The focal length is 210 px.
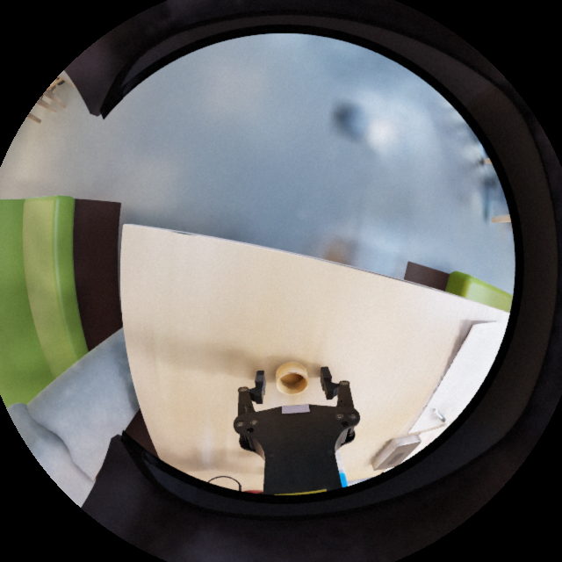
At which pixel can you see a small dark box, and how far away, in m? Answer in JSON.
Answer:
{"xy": [402, 446], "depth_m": 0.218}

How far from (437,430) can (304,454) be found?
0.359 m

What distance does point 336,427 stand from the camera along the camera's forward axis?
11.3 centimetres

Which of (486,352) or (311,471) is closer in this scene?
(311,471)

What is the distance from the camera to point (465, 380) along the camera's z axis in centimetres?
20.8

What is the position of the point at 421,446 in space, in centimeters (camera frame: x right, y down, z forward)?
(27.2, 32.2, 24.8)

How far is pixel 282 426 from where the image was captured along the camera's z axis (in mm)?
119

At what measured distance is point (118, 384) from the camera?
27.3 cm

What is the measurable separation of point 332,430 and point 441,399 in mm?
246

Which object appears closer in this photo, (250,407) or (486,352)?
(250,407)

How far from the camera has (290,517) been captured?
0.029ft

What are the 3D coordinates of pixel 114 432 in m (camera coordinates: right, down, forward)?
(-0.292, 0.266, 0.212)

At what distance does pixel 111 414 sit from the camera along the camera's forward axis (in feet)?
0.733

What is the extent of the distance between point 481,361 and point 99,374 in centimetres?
64.7

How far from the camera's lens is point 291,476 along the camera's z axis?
3.14 inches

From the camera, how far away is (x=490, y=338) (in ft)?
0.626

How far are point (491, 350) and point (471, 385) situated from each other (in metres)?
0.066

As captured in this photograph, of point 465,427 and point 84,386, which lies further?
point 84,386
